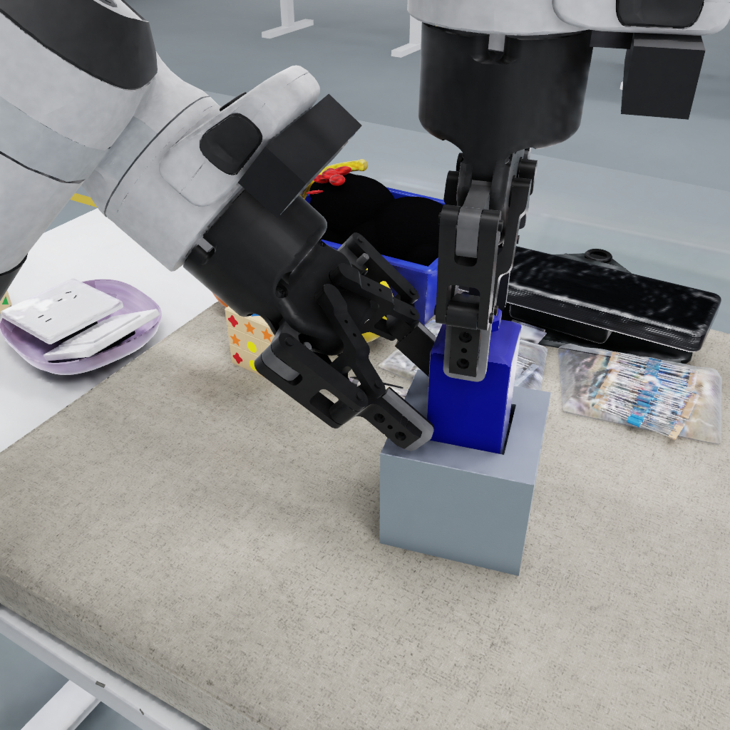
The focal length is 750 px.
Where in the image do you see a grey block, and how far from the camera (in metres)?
(440,488), 0.437 metres

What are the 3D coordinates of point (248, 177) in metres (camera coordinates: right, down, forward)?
(-0.056, -0.090, 0.359)

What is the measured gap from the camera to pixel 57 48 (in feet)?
0.935

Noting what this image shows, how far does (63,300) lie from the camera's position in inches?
30.11

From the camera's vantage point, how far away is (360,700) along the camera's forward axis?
0.393 m

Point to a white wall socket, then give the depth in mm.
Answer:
[88,306], 753 mm

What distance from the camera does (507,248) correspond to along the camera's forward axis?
353 millimetres

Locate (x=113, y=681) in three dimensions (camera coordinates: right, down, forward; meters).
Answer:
(-0.153, 0.193, 0.460)

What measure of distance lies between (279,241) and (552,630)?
0.265 meters

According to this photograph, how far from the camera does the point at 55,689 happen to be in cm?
120.9

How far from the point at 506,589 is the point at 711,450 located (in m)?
0.208

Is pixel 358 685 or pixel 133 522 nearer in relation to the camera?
pixel 358 685

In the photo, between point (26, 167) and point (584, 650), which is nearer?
point (26, 167)

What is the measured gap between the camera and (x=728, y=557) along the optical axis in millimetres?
469

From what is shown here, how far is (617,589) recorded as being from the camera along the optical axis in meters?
0.449

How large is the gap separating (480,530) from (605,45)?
26.8cm

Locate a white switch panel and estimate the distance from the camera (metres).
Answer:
(106, 335), 0.698 metres

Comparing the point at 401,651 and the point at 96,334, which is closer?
the point at 401,651

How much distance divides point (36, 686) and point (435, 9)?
1.258 meters

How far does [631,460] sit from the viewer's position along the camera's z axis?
541 millimetres
